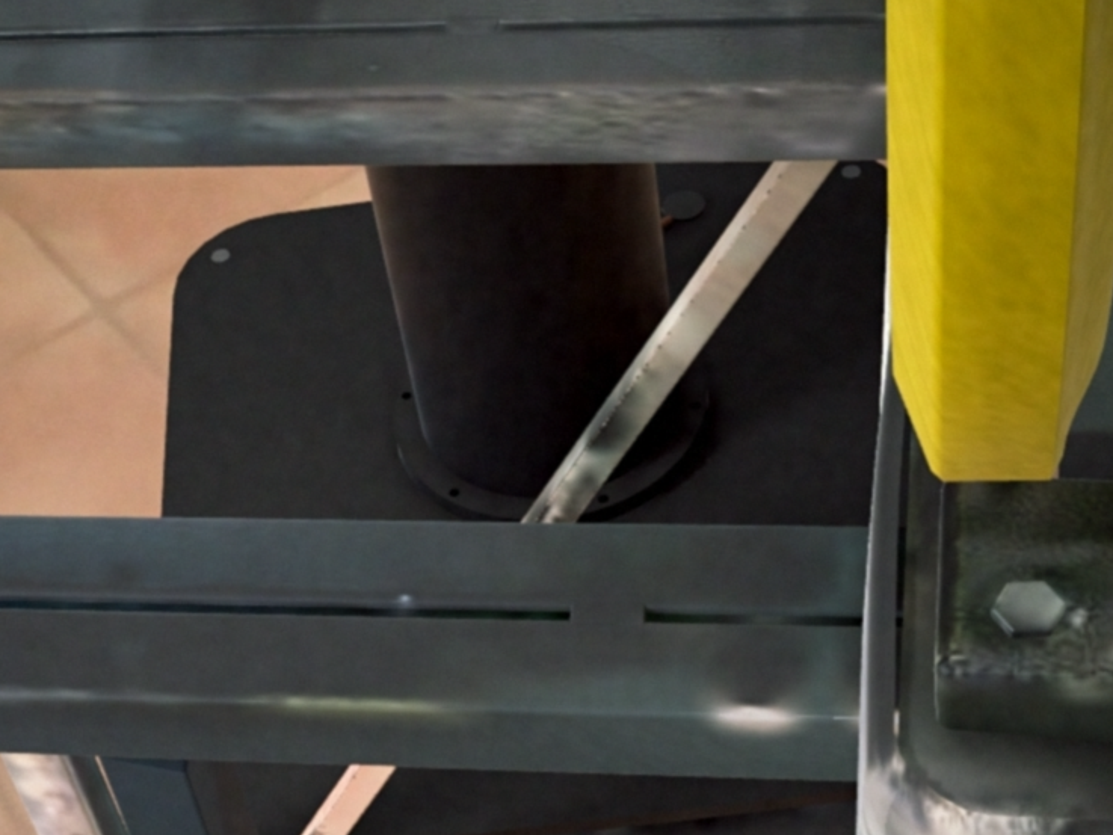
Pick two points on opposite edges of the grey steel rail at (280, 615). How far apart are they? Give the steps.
True size ≈ 6.8 cm
Edges: (277, 762), (283, 519)
Size in the image = √((283 - 277)² + (762 - 519)²) = 243 px
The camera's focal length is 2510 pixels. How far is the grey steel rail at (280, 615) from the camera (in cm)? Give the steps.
Depth = focal length · true size / size in the image = 2510 · 6.8 / 243 = 70.2 cm
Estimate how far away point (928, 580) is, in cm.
58.6
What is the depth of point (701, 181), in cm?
166.3
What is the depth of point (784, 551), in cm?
66.9
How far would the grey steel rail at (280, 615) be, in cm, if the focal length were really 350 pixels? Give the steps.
Depth = focal length · true size / size in the image = 350 · 6.8 / 243 = 9.8 cm
